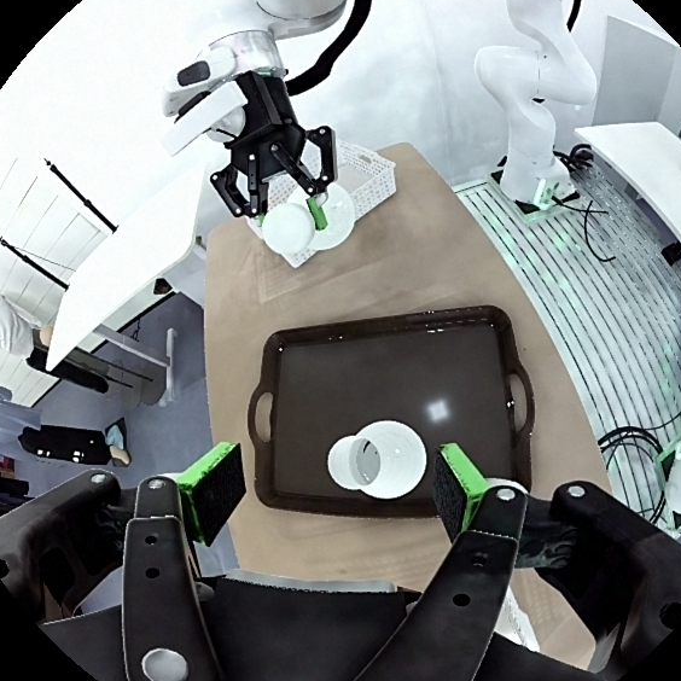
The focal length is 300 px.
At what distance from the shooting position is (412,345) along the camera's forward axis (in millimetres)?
437

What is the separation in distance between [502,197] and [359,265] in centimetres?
47.5

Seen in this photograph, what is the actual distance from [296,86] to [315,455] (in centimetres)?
49.3

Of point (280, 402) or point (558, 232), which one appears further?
point (558, 232)

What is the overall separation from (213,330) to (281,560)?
1.512 feet

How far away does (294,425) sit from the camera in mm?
451

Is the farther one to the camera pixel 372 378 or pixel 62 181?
pixel 62 181

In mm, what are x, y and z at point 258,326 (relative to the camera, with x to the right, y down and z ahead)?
(-155, -26, 553)

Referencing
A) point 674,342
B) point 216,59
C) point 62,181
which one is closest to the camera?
point 216,59

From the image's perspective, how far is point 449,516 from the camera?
0.08 metres

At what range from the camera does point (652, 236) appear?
1.491 feet

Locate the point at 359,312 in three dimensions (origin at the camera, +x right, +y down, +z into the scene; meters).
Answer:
(0.031, -0.047, 0.493)

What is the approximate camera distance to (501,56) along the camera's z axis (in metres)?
0.31

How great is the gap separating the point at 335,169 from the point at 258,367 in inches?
14.37

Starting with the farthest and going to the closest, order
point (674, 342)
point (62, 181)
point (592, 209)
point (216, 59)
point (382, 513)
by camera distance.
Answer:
point (62, 181), point (592, 209), point (674, 342), point (382, 513), point (216, 59)

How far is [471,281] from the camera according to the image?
446mm

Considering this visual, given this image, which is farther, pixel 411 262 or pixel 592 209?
pixel 592 209

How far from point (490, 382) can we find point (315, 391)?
0.26 m

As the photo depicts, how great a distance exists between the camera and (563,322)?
1.643ft

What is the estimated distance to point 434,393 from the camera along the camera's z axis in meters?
0.40

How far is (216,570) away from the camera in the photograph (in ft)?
4.08

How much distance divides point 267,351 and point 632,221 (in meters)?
0.99

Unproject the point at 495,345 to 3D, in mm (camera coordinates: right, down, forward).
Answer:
(226, 9, 394)
